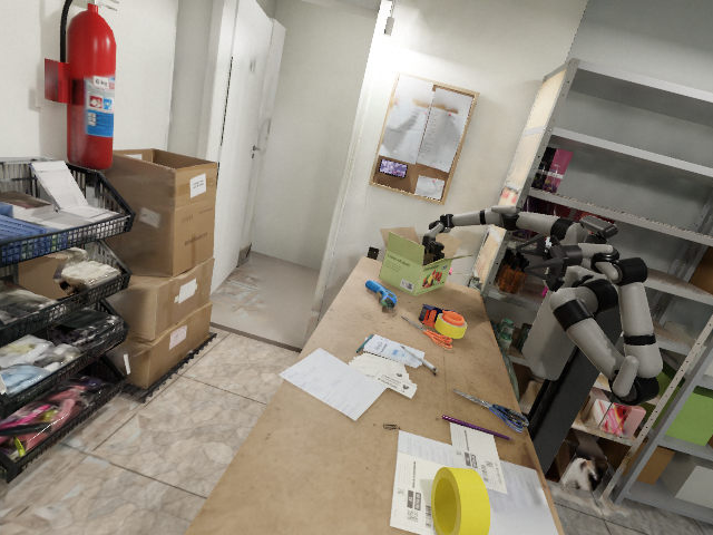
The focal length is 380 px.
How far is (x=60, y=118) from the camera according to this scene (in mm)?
1650

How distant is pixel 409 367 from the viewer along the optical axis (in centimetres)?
103.1

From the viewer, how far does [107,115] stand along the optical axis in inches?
65.37

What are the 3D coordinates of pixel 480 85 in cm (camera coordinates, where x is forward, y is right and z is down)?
(190.5, 64.0, -93.5)

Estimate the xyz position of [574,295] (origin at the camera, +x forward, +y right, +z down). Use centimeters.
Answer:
(103.6, 61.6, 8.0)

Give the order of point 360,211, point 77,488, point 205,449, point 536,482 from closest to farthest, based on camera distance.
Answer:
point 536,482 → point 77,488 → point 205,449 → point 360,211

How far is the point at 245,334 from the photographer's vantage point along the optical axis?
8.774 ft

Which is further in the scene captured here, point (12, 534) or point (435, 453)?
point (12, 534)

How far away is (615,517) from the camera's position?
191.6 centimetres

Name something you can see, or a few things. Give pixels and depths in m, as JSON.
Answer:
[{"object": "thank you card", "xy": [383, 343], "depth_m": 1.100}, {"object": "green cardboard box", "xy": [398, 261], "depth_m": 1.549}, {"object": "paper sheet", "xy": [345, 386], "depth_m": 0.885}]

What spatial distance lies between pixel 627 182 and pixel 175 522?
8.401ft

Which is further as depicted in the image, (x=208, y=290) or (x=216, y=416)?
(x=208, y=290)

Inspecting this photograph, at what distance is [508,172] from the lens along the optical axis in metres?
1.97

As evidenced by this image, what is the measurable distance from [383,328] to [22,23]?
168.1 cm

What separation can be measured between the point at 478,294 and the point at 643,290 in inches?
35.22

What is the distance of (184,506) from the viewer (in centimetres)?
150.9

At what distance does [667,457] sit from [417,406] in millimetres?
2075

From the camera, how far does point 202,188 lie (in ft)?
6.78
